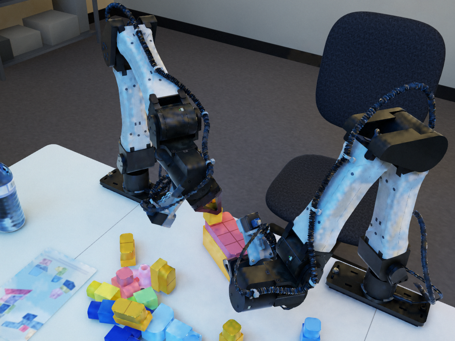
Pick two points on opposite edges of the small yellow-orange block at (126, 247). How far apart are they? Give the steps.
Real size: about 7.2 cm
Edge pixels: (126, 233), (128, 266)
Apparent size = sqrt((128 - 126)^2 + (266 - 233)^2) = 33 px
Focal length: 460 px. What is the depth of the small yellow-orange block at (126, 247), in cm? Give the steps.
Distance = focal length * real size / apparent size = 460 * 7.2 / 33 = 100.4 cm
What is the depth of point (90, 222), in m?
1.079
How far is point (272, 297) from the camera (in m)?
0.749
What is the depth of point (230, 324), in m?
0.799
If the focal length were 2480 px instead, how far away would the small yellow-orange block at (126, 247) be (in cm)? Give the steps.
Distance = focal length * real size / apparent size = 2480 * 7.2 / 33 = 541.1 cm
